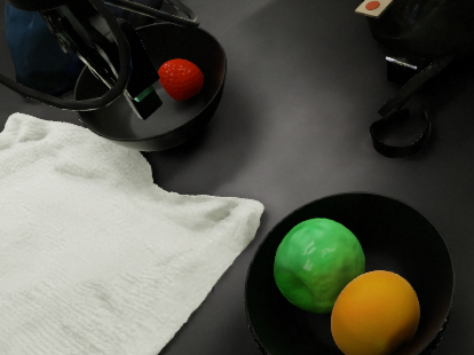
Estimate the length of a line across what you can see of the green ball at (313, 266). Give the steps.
Physical size ≈ 7.8 cm
Edges: (287, 299), (346, 228)
Size in the image = √((346 - 287)² + (299 - 228)²) = 92 px
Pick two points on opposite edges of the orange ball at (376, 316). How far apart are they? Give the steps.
Physical size ≈ 6.9 cm
Edges: (332, 316), (420, 316)
Size in the image = 420 - 332 = 88 px
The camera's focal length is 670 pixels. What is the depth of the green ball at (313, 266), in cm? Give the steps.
Depth = focal length × physical size / size in the image = 670 × 7.8 / 92 = 56.8 cm
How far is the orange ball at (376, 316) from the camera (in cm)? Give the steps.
Depth = focal length × physical size / size in the image = 670 × 6.9 / 88 = 52.5 cm
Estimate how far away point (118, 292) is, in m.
0.650
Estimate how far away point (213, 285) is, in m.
0.647
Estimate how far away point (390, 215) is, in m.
0.584
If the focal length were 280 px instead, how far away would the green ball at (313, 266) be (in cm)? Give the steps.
Depth = focal length × physical size / size in the image = 280 × 7.8 / 92 = 23.7 cm
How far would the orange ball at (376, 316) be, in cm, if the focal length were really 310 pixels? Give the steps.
Depth = focal length × physical size / size in the image = 310 × 6.9 / 88 = 24.3 cm
